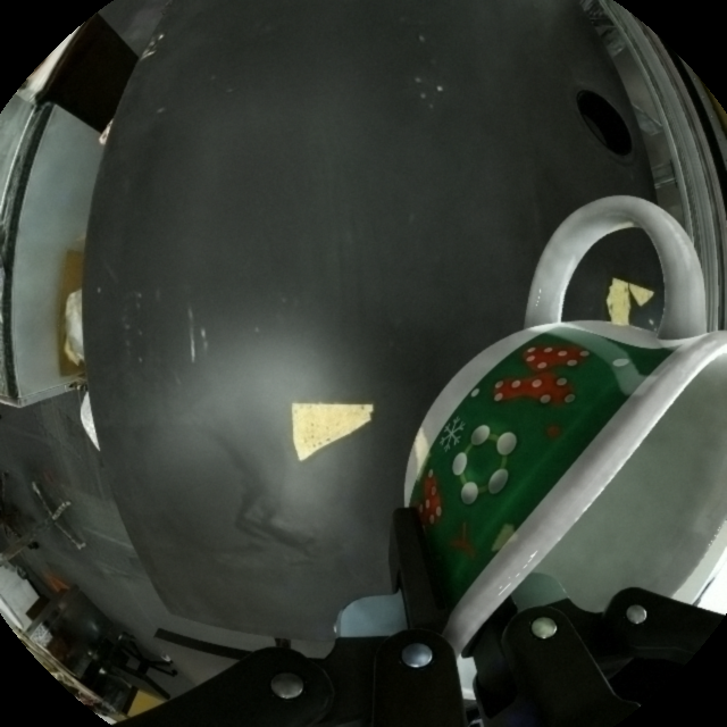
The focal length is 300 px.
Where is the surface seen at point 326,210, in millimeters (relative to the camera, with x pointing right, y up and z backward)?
(-21, 88, -160)

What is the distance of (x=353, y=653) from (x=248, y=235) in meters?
0.188

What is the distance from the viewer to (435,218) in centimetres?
16.3

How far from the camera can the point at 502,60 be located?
0.458 feet

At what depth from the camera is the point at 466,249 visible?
0.167m

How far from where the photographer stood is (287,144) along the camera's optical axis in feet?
0.495

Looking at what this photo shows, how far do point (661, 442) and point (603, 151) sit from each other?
9.42 inches

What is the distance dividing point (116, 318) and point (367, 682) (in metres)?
0.234

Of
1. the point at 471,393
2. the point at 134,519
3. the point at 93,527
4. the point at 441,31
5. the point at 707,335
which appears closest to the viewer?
the point at 707,335

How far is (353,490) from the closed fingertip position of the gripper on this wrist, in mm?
122

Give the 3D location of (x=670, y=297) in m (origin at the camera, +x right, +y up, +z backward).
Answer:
(0.066, 0.014, -0.040)

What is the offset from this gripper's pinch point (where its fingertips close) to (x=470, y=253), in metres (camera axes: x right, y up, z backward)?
(0.047, 0.113, -0.092)

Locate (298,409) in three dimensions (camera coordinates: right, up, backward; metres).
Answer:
(-0.039, -0.028, -0.178)

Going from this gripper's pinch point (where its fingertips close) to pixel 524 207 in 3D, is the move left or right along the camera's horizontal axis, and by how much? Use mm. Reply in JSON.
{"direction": "right", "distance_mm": 88}

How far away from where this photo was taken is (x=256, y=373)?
0.569ft

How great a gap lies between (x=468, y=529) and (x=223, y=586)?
274 millimetres

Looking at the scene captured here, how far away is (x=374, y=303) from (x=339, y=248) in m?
0.038

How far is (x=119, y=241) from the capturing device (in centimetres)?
15.4

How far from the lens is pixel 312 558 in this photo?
0.198m

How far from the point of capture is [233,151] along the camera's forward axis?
14.9cm

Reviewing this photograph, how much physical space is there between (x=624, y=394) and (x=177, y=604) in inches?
15.39

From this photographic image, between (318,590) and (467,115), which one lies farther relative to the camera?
(318,590)

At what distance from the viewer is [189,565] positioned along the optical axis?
19.8cm

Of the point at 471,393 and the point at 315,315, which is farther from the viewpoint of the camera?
the point at 315,315

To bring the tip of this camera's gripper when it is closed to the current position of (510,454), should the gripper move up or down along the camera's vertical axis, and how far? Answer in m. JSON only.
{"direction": "up", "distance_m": 0.031}

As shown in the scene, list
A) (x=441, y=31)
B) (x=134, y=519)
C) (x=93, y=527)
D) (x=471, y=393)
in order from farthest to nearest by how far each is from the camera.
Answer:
(x=93, y=527)
(x=134, y=519)
(x=441, y=31)
(x=471, y=393)

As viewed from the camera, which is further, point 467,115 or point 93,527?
point 93,527
